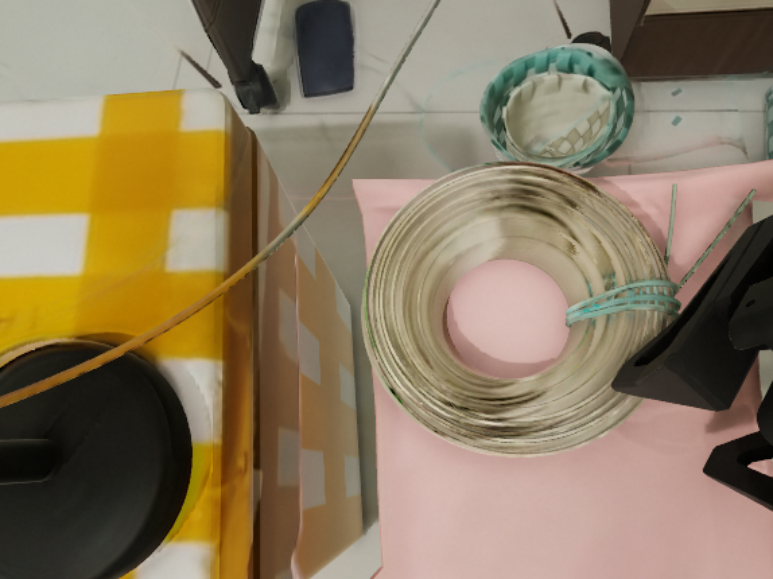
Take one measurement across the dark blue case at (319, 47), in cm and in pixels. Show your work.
Real span ~ 8.3 cm
Edge pixels: (297, 50), (354, 44)
Span in the image = sqrt((354 - 297)**2 + (50 - 44)**2) = 57 px
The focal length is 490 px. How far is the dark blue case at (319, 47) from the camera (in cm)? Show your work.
Depth = focal length * real span / span in the image = 490 * 8.3 / 57 = 71.4 cm
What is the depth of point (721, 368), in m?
0.136
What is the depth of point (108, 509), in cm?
20.3
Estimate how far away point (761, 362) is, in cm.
24.8
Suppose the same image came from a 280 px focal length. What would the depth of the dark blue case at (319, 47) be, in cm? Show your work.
Depth = focal length * real span / span in the image = 280 * 8.3 / 57 = 40.8 cm
